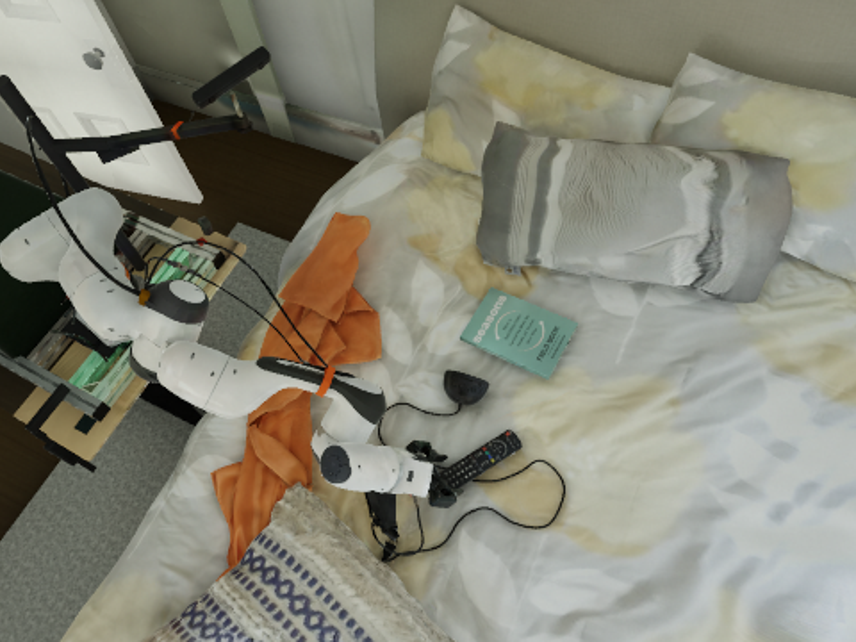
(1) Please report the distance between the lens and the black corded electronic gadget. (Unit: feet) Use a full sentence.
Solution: From the viewpoint of this photo, the black corded electronic gadget is 5.2 feet away.
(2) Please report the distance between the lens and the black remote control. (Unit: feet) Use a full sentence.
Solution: From the viewpoint of this photo, the black remote control is 5.0 feet away.
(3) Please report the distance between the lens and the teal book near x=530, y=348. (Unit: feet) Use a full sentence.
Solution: From the viewpoint of this photo, the teal book near x=530, y=348 is 5.3 feet away.
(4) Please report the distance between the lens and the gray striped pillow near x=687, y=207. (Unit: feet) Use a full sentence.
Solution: From the viewpoint of this photo, the gray striped pillow near x=687, y=207 is 5.0 feet away.
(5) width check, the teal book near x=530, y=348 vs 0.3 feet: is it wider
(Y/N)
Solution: Y.
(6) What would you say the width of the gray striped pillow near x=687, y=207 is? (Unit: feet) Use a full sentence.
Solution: In reality, the gray striped pillow near x=687, y=207 is 1.0 feet wide.
